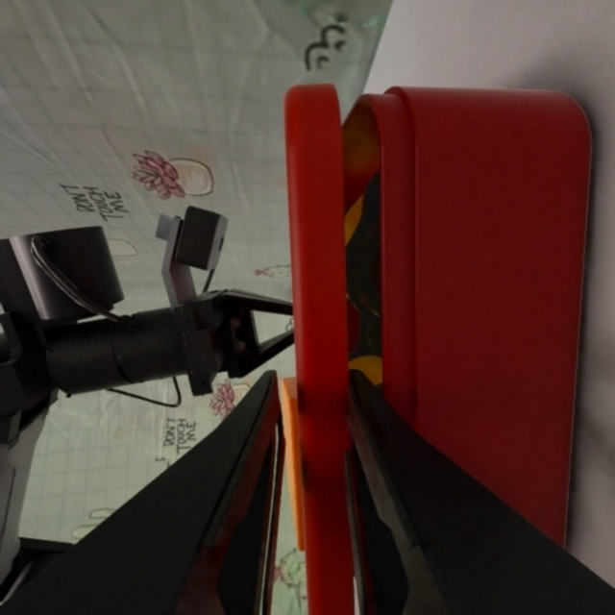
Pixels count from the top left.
Query: what's the real distance point (576, 319) to the red case lid near (330, 337)
Result: 0.070 metres.
Query: I'd like the distance from the camera to the red case lid near (330, 337).
Result: 0.083 metres.
Query: Estimate the distance that separates point (287, 151) and point (249, 321).
Result: 0.200 metres.
